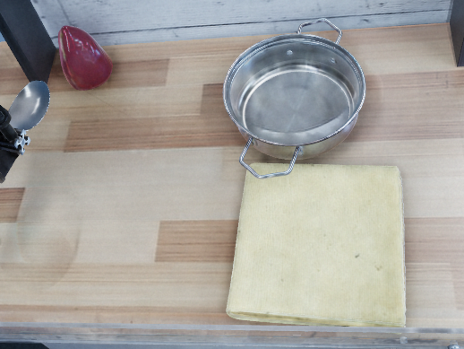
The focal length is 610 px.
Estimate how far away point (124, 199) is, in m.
0.428
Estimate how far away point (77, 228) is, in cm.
42.2
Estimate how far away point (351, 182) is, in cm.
39.4
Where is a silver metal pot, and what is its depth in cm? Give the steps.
Location: (270, 107)
Endpoints: (237, 126), (360, 65)
Apparent span = √((360 - 237)² + (126 - 65)²) = 137 px
True span ≈ 9.6 cm
Distance from the camera = focal length × true span / apparent span = 610 × 9.6 / 137 = 42.7 cm
